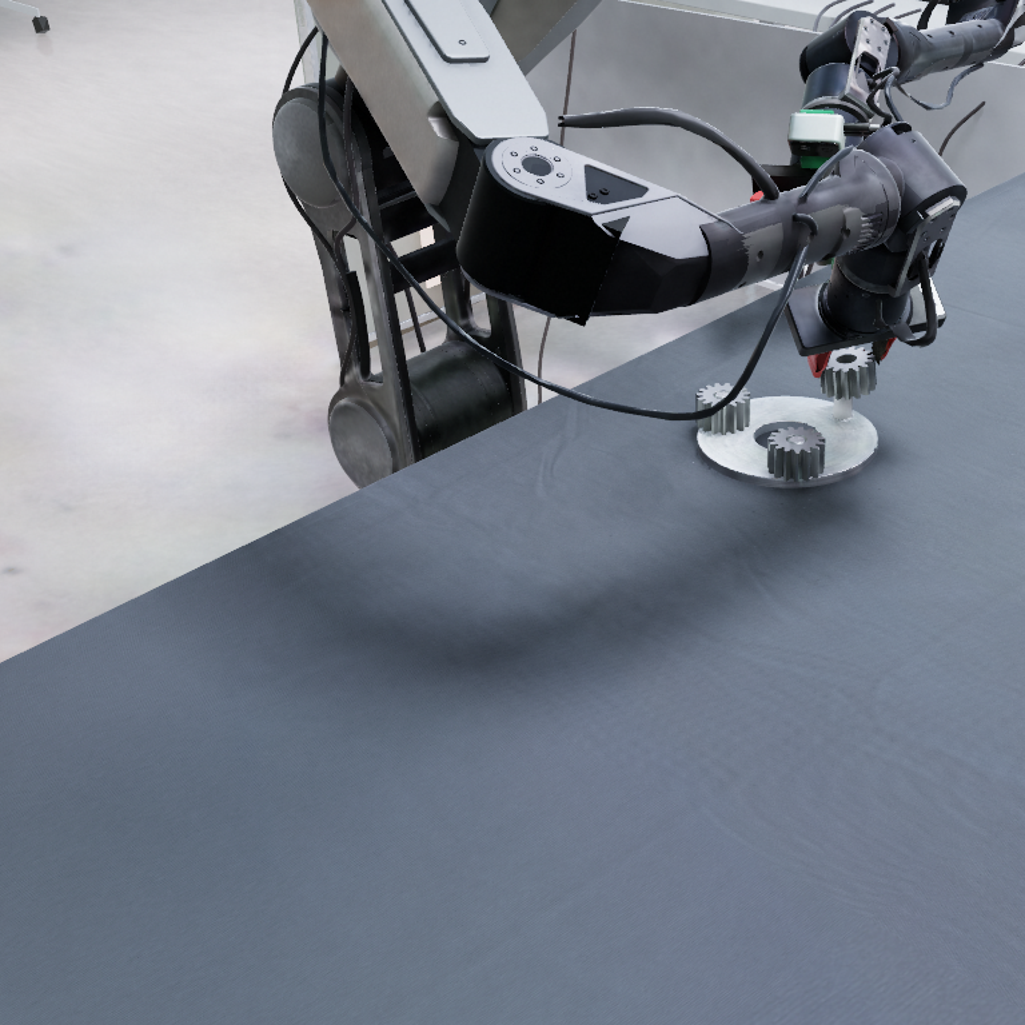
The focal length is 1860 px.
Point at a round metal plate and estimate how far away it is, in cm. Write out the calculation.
Position in the image: (848, 446)
Endpoints: (696, 442), (877, 442)
Apparent span = 877 − 696 = 181 px
Physical span ≈ 13.7 cm
Depth = focal length × physical span / apparent span = 1860 × 13.7 / 181 = 140.8 cm
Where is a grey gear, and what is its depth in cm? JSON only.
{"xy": [854, 375], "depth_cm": 142.6}
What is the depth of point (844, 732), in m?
1.14
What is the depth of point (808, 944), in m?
0.98
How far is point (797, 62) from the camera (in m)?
2.68
